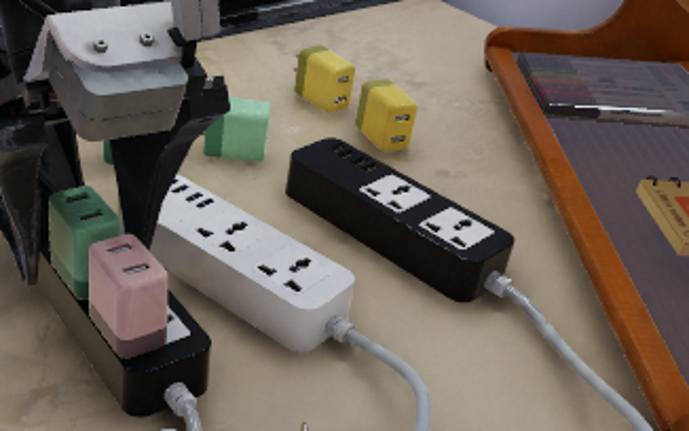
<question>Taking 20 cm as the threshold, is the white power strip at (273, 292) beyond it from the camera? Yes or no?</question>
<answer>yes</answer>
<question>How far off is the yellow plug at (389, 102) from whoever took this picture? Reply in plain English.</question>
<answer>The yellow plug at (389, 102) lies at roughly 66.9 cm from the camera.</answer>
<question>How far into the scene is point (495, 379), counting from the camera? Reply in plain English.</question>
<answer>Point (495, 379) has a depth from the camera of 49.0 cm.</answer>
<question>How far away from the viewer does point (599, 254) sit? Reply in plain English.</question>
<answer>Looking through the camera, point (599, 254) is about 56.3 cm away.</answer>
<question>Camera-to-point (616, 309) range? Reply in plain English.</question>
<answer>The distance from the camera to point (616, 309) is 51.8 cm.</answer>
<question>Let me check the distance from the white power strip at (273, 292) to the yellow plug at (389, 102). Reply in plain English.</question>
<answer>Straight-line distance, the white power strip at (273, 292) to the yellow plug at (389, 102): 24.4 cm.</answer>
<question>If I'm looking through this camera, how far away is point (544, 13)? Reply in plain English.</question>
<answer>Point (544, 13) sits 97.0 cm from the camera.</answer>
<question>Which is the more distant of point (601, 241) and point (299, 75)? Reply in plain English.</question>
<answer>Comparing point (299, 75) and point (601, 241), the more distant object is point (299, 75).</answer>
